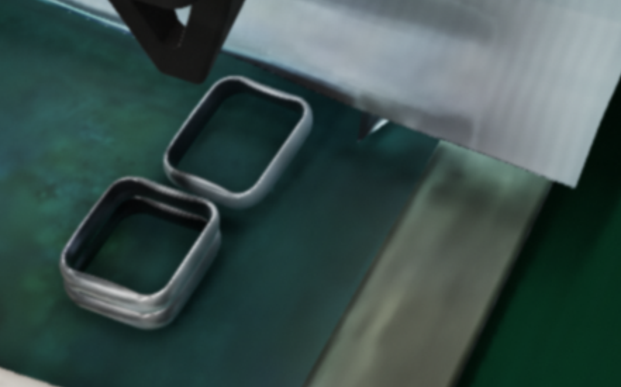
Query: Can you tell how far the point at [159, 106] is from the camera? Reply in plain English.
Result: Close to 20.4 in.
Query: What's the depth to the point at [362, 199]? Reply in plain English.
Result: I'd estimate 19.2 in.
Query: Along the viewing direction, how far away is the point at [342, 301]? Reply in plain English.
Result: Depth: 18.0 in.
Query: How far from the camera would you say the point at [165, 131] is? Reply in plain English.
Result: That's 20.1 in.
Query: Say the depth of the point at [520, 94]. Reply in plain English.
Result: 18.8 in.
Query: Checking: how far is the point at [345, 308] from my camera right now? Reply in plain English.
Result: It's 18.0 in away.
Query: How far is the point at [38, 345] from me, looking through this camera? Reply in plain English.
Result: Depth: 17.7 in.
